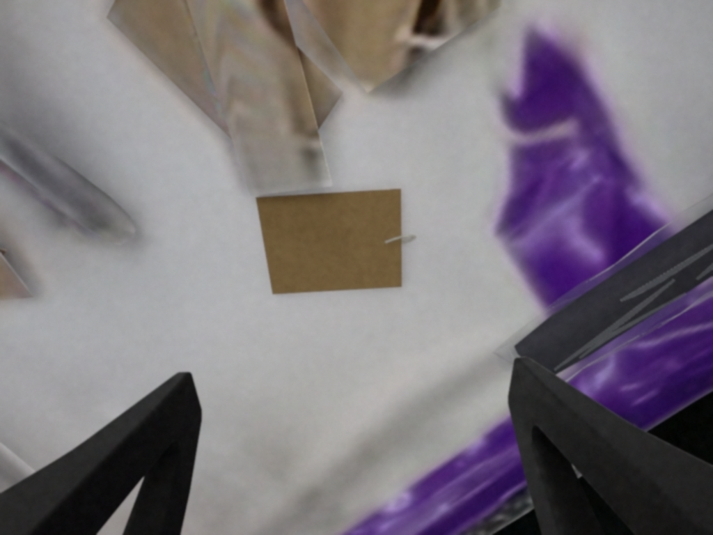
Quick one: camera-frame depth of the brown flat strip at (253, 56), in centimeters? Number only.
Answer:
13.8
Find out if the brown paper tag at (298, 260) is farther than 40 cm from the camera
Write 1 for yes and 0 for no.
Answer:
0
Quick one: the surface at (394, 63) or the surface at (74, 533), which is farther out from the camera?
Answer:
surface at (394, 63)
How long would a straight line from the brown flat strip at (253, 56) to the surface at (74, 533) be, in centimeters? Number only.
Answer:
12.2
